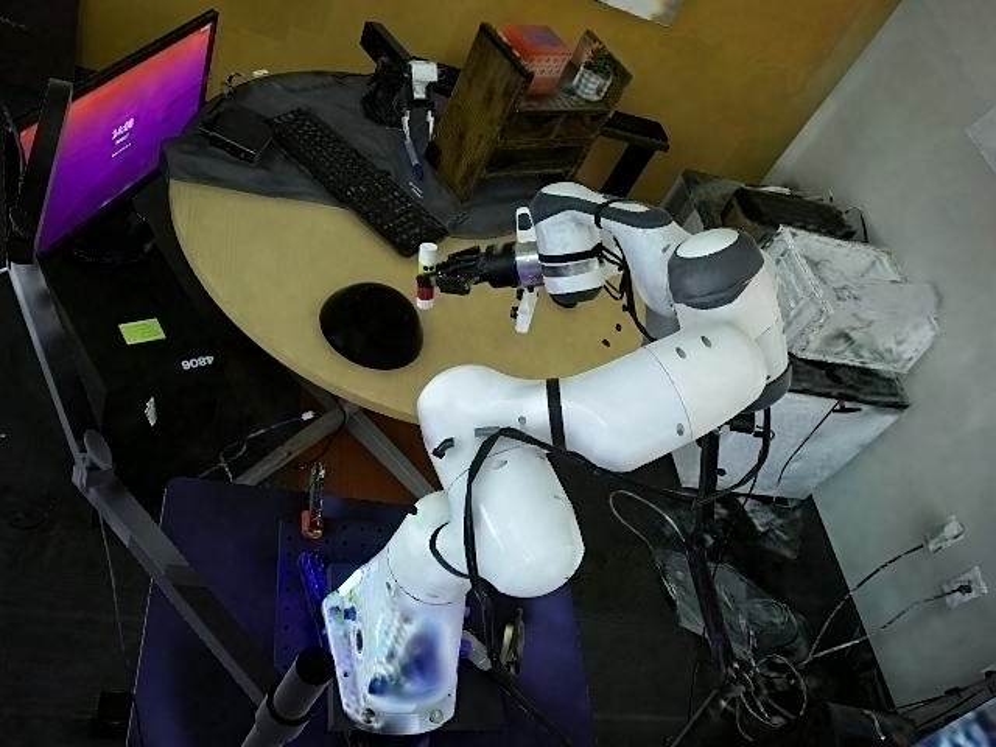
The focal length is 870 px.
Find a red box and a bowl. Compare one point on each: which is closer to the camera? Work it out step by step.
Red box: pixel (534, 49), depth ~ 175.9 cm
Bowl: pixel (349, 315), depth ~ 153.1 cm
Comparison: 153.1 < 175.9
Closer to the camera: bowl
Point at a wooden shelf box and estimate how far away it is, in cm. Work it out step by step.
Position in the image: (557, 122)
Edges: (454, 88), (592, 145)
Size in pixels = sqrt((592 - 454)**2 + (145 - 88)**2) = 149 px
Actual size ~ 35.3 cm
Depth = focal length * actual size / size in pixels = 870 * 35.3 / 149 = 206.1 cm
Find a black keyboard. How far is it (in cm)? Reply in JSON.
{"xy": [360, 182], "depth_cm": 182.5}
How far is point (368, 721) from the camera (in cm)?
101.5
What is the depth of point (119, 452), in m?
1.731
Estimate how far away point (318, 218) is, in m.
1.738
